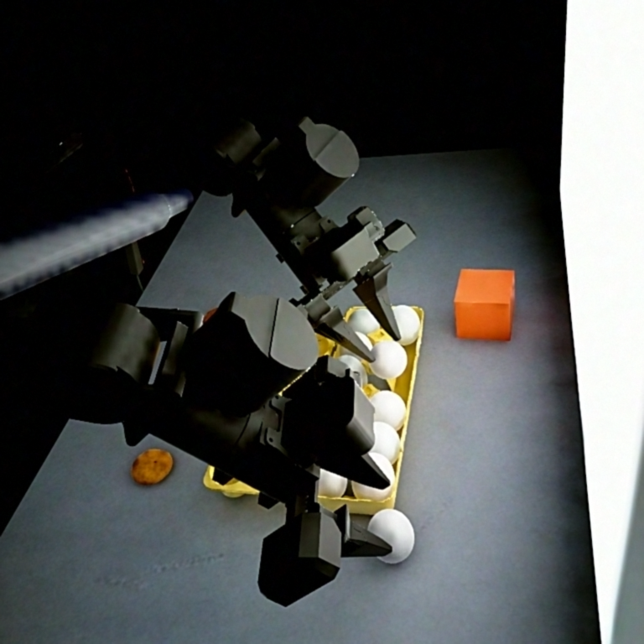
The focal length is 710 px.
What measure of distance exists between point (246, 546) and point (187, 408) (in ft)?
0.85

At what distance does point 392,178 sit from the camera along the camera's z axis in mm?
1135

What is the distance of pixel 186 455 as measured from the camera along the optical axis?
30.48 inches

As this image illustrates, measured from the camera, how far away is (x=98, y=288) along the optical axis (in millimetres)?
1870

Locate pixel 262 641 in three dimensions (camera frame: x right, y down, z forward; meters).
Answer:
(-0.050, 0.269, 0.602)

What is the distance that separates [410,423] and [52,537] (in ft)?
1.26

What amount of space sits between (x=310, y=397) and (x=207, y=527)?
26.4 centimetres

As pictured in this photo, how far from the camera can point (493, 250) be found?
3.107 feet

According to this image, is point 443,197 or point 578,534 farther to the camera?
point 443,197

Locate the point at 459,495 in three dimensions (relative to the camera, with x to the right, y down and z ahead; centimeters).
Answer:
(13.0, 16.4, 67.3)

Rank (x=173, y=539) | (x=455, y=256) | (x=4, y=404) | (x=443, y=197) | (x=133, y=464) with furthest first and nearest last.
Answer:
1. (x=4, y=404)
2. (x=443, y=197)
3. (x=455, y=256)
4. (x=133, y=464)
5. (x=173, y=539)

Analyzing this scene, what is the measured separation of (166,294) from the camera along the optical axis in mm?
1008

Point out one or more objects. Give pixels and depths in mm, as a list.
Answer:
- orange cube (495, 305): 785 mm

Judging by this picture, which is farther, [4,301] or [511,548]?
[4,301]

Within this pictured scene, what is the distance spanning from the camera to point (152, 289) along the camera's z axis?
1.02 m

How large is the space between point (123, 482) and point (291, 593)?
34.8 centimetres

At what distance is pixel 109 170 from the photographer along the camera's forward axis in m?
2.40

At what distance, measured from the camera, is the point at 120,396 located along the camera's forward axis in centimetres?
43.6
